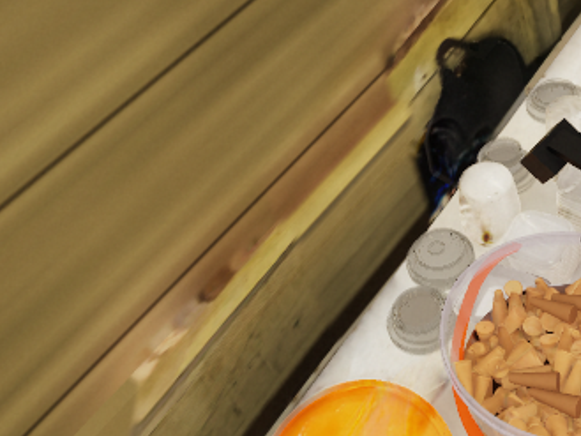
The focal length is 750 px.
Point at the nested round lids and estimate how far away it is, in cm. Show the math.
Pixel: (408, 311)
Opposite edges: (397, 320), (441, 298)
Span in the image = √((441 − 397)² + (320 − 298)²) = 49 px
Actual span ≈ 5.4 cm
Depth = focal length × actual span / span in the image = 750 × 5.4 / 49 = 82.7 cm
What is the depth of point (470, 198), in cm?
87.0
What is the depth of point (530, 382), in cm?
60.1
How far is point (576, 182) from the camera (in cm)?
85.6
